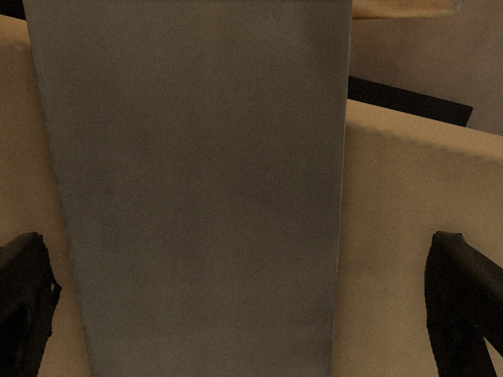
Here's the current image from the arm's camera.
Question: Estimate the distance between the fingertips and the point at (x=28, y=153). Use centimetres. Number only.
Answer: 5.2

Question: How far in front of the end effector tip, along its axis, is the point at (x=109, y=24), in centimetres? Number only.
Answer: 0.6

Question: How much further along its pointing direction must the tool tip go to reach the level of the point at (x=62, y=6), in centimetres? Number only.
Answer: 0.7

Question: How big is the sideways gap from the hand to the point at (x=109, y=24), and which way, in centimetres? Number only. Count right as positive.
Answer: -2.0

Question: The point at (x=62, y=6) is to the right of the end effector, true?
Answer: no

